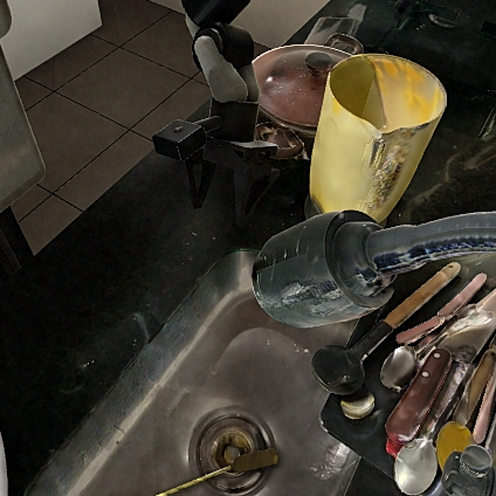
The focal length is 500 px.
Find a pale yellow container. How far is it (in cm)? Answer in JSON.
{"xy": [371, 119], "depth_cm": 68.2}
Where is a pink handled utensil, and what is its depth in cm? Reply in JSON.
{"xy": [445, 312], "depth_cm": 62.5}
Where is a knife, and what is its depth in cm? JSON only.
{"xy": [404, 420], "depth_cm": 52.7}
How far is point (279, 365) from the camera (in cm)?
70.0
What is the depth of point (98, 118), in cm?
219.4
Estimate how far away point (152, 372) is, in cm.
64.9
